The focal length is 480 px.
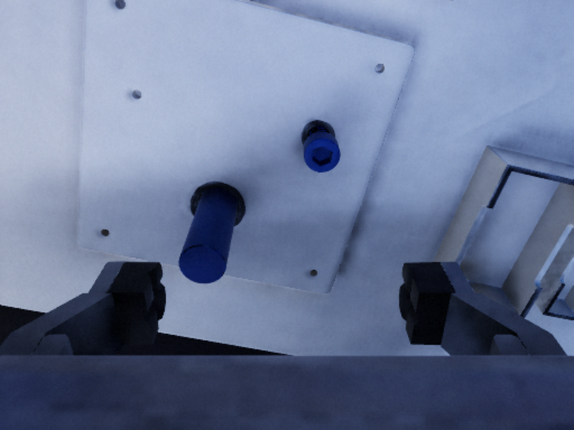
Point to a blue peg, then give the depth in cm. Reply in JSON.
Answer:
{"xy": [211, 259], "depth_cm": 15.5}

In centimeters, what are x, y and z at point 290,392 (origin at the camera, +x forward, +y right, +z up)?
(8.2, 0.1, -3.1)

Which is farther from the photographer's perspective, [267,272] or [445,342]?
[267,272]

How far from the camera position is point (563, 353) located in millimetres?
101

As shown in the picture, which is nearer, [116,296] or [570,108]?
[116,296]

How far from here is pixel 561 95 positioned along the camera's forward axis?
0.180 m

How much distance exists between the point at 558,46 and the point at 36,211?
0.709ft

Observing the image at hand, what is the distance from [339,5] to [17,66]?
0.119 metres

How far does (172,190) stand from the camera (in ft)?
0.620

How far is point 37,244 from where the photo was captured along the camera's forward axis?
0.211 m

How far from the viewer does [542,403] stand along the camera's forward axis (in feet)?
0.260

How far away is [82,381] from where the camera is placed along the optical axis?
8.4 cm

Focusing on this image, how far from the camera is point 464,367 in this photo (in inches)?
3.42

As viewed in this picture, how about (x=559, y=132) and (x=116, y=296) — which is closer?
(x=116, y=296)

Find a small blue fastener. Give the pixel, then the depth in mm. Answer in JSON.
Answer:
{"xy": [325, 155], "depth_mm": 168}

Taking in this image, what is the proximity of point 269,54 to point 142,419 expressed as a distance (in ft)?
0.412

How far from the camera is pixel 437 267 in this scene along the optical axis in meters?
0.133

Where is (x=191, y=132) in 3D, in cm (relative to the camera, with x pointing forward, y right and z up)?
(17.7, -3.6, 3.1)

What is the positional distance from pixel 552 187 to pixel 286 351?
5.68 inches
